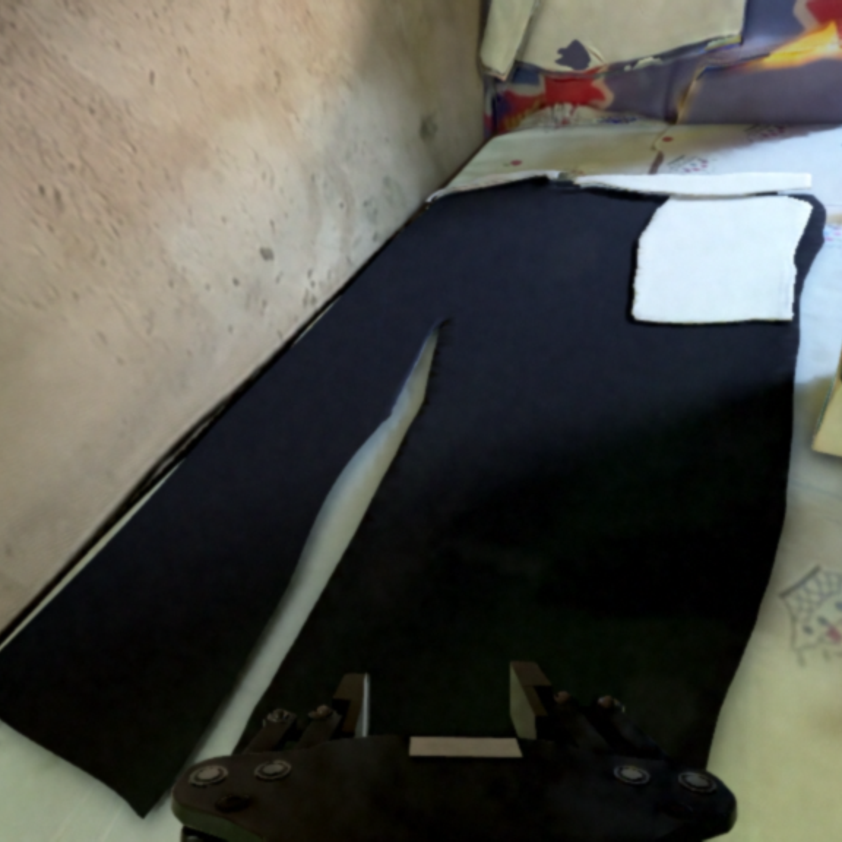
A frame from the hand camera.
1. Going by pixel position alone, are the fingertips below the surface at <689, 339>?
yes
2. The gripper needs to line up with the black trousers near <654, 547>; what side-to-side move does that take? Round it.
right: 12cm
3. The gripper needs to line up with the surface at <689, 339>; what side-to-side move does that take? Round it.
right: 20cm
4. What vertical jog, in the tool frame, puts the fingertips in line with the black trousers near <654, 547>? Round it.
up: 2cm
